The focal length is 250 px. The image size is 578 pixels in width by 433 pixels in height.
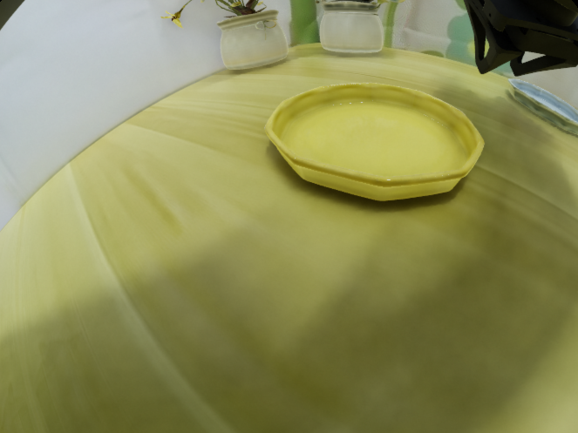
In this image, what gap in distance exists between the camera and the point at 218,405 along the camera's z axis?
1.95 inches

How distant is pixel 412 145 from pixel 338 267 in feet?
0.251

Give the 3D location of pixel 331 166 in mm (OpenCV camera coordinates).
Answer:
(15, -17, 85)

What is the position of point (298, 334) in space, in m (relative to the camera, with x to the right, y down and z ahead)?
(0.003, 0.031, 0.062)

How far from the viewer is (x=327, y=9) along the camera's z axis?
257 mm

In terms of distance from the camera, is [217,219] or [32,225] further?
[32,225]

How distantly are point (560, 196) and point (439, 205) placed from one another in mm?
85

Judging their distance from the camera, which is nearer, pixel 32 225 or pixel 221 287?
pixel 221 287

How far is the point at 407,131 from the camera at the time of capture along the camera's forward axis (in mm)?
120

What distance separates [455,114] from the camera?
11.3 cm

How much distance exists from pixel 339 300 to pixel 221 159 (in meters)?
0.096

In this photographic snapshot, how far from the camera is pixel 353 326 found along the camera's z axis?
0.061 metres

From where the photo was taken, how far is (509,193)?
0.274 feet

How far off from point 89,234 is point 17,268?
84mm

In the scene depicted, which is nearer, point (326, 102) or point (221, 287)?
point (221, 287)

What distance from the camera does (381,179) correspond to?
0.077 m

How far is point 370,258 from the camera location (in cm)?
7.5
